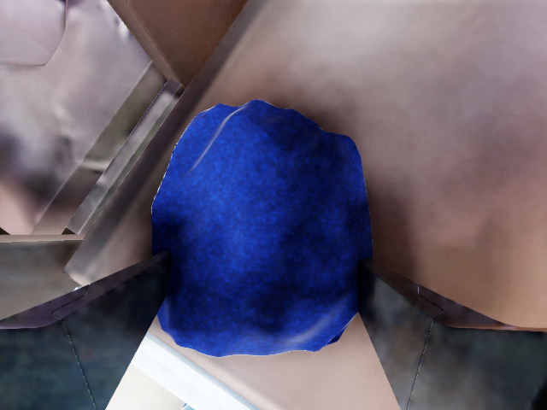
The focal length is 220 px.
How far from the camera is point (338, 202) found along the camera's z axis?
0.094 meters

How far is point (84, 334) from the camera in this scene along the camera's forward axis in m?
0.060

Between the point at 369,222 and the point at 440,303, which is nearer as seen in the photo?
the point at 440,303

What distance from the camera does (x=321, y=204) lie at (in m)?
0.090

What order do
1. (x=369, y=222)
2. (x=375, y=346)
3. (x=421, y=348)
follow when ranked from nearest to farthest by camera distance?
(x=421, y=348) → (x=375, y=346) → (x=369, y=222)

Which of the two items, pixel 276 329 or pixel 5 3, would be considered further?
pixel 5 3

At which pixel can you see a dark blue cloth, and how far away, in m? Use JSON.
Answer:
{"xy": [232, 241], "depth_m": 0.093}

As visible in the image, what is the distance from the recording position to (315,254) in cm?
8.7

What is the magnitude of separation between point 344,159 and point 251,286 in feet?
0.233

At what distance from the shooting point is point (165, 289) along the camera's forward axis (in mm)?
96

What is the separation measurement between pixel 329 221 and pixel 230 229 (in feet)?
0.135

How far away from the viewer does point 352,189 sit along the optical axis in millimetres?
103

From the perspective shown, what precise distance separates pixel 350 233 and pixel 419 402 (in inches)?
2.06

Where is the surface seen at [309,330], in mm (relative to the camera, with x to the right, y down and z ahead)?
(14, 49, 87)

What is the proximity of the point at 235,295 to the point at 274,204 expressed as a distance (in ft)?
0.132

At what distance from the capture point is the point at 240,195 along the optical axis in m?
0.095

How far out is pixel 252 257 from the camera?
0.091 m

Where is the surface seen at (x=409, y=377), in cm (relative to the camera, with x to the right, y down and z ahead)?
(3.9, 4.9, 6.3)
